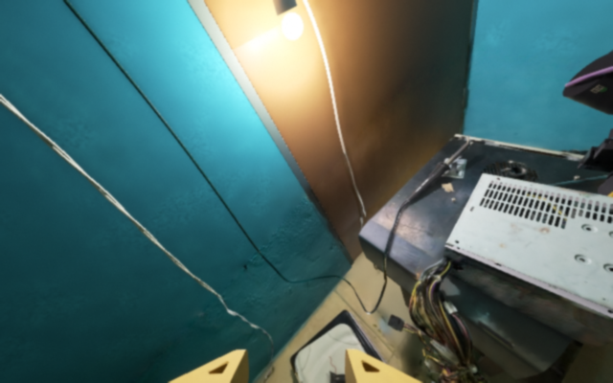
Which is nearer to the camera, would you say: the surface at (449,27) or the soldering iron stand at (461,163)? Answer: soldering iron stand at (461,163)
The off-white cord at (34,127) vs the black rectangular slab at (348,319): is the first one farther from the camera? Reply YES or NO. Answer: NO.
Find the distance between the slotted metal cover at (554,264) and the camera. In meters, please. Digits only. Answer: 0.213
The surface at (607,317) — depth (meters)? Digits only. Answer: 0.180
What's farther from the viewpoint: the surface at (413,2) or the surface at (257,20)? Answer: surface at (413,2)
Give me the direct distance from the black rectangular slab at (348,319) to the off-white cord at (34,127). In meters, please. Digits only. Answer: 0.793
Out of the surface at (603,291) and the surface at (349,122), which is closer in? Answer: surface at (603,291)
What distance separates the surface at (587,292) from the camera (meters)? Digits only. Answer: 0.192
